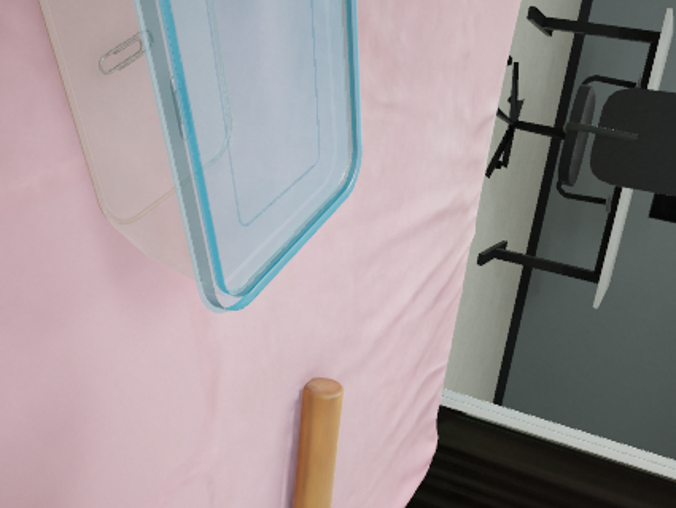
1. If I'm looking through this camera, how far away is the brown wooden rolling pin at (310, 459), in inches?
Looks like 19.0 inches.
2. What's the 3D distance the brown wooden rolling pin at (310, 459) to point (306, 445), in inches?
Straight line: 0.4 inches.
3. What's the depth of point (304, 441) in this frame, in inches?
The camera is 19.0 inches from point (304, 441).
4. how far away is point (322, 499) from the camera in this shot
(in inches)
About 19.5 inches.
